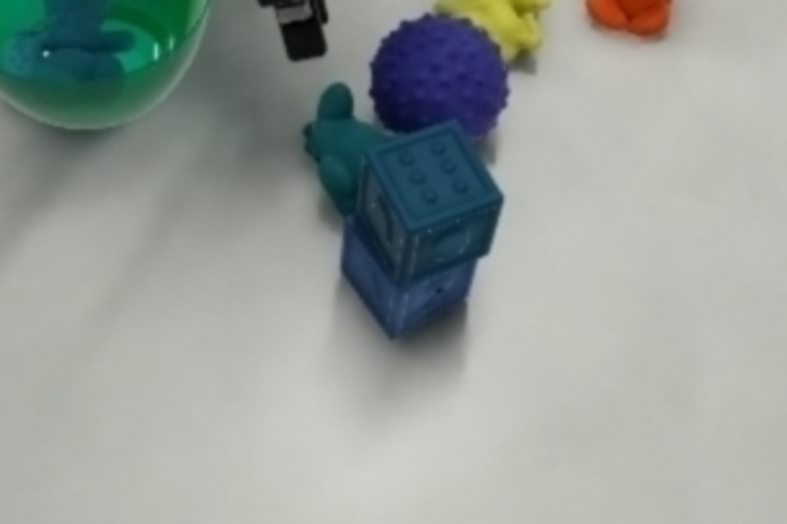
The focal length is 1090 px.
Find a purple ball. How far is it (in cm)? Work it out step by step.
Pixel: (411, 83)
Edges: (371, 68), (507, 82)
Span in pixels = √((507 − 371)² + (82 − 68)²) = 137 px
Real span ≈ 8.1 cm
Depth = focal length × real span / span in pixels = 1090 × 8.1 / 137 = 64.4 cm
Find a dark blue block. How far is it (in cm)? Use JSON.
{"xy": [419, 225], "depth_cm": 51.8}
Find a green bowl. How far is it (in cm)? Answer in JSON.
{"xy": [169, 14], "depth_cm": 70.1}
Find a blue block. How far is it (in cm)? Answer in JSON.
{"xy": [434, 290], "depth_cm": 58.0}
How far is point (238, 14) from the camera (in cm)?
73.9
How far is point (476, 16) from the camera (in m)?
0.715
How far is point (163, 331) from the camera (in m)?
0.588
